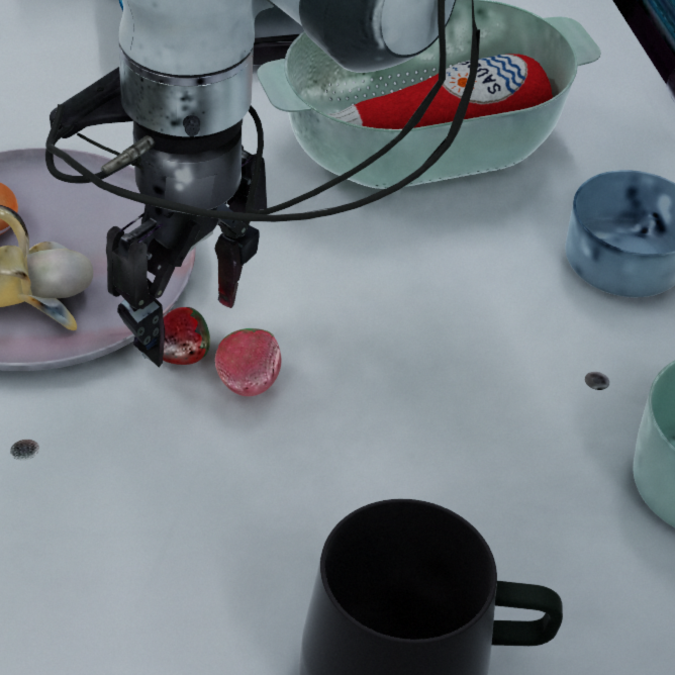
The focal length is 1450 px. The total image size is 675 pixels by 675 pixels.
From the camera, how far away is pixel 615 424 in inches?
44.51

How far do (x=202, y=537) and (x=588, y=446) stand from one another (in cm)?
30.5

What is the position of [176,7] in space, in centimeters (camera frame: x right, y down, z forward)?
(-9.9, -20.2, 89.1)

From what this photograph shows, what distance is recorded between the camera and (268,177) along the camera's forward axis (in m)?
1.317

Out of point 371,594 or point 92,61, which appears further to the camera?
point 92,61

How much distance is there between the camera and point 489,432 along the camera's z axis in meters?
1.117

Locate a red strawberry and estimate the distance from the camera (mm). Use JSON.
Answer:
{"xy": [189, 325], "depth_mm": 1122}

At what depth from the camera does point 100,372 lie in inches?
44.71

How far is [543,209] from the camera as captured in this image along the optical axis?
1.308m

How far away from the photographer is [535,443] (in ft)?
3.649

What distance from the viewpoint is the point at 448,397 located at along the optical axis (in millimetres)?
1140

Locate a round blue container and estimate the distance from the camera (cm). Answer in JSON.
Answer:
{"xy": [608, 224], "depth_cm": 129.3}

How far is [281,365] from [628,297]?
30.6cm

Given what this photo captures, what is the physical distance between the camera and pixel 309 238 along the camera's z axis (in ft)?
4.138

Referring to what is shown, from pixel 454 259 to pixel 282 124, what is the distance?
0.234 metres

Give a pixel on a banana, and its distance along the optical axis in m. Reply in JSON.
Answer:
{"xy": [10, 274], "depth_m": 1.113}

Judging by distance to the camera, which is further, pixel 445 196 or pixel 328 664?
pixel 445 196

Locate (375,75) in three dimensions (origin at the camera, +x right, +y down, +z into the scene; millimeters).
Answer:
(36, -248, 1382)

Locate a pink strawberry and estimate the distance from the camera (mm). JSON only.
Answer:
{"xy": [243, 359], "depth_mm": 1096}

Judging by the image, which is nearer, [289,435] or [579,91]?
[289,435]

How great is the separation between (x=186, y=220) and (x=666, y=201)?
0.458 meters
